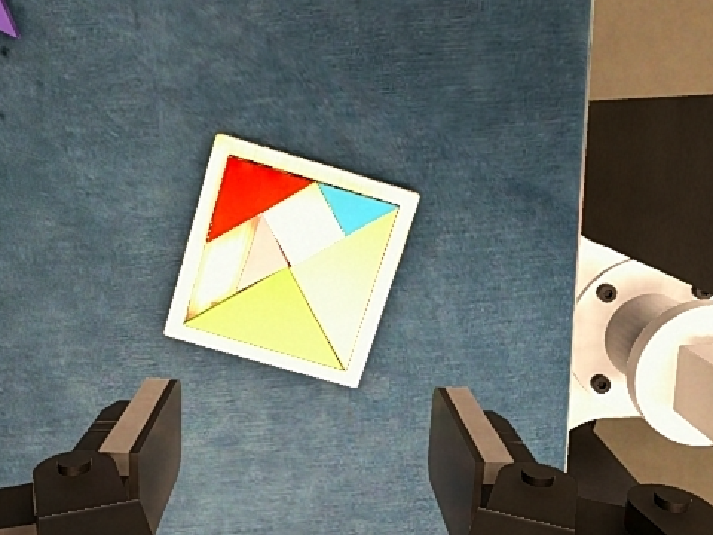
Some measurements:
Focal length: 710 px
Need depth of the tangram tray at 205,283 from the camera. Round it. -> 40cm
How far is the surface at 385,226 from me, looking through this camera? Round it. -> 39cm
Work out how far the surface at 216,210 is from the tangram tray at 205,283. Round it. -> 4cm
Which of the surface at 684,161 and the surface at 216,210 is at the front, depth-wise? -> The surface at 216,210
Is the surface at 199,238 nearer to the camera than the surface at 115,531, or the other way round? -> The surface at 115,531
What's the z-distance of the surface at 181,286 from the camera? Round it. -> 39cm
How far off is the surface at 577,406 from whoever took this picture? Round it. -> 100cm
Using depth, how far is the surface at 115,531 from the surface at 181,286? Round it. -> 32cm
